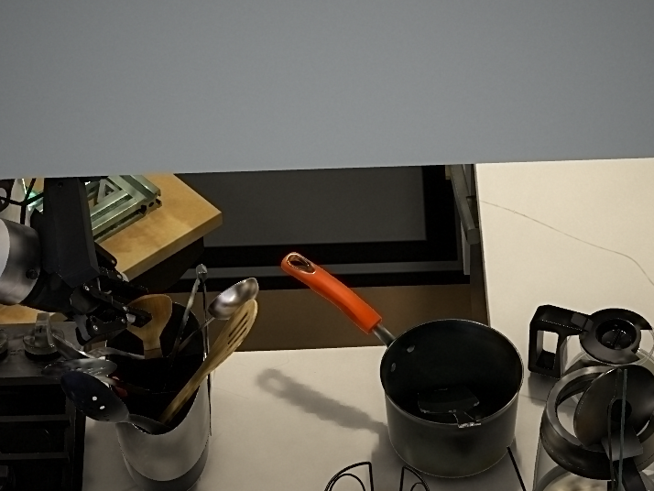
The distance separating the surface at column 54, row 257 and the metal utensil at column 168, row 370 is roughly 36 cm.
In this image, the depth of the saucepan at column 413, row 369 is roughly 317 cm.
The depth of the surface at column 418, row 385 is 320 cm.
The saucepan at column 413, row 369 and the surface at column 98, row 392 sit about 49 cm from each other.
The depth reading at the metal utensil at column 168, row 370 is 310 cm.
